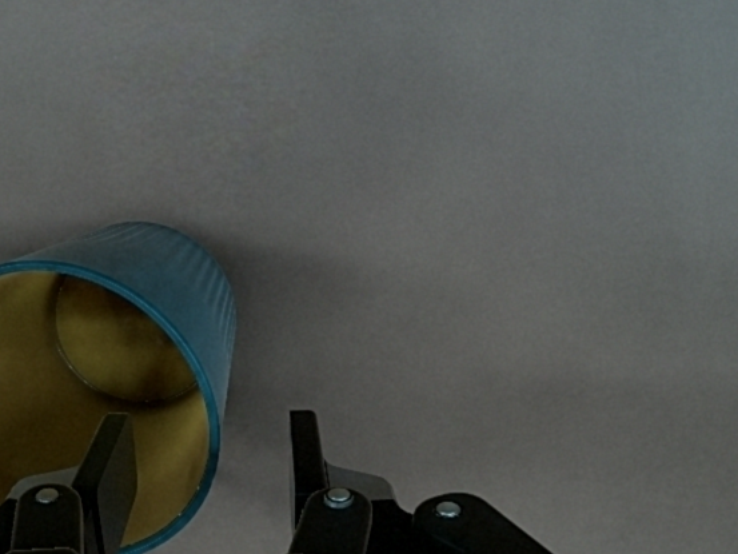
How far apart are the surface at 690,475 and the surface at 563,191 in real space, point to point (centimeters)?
14.2 cm

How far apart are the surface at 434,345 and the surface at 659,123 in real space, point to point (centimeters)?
11.8 cm

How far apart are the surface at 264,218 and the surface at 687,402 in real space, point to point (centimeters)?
18.8 cm

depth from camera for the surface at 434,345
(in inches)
10.2 in

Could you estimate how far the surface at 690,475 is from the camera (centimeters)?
28.4 cm

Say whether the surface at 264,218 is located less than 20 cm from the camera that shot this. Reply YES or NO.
NO

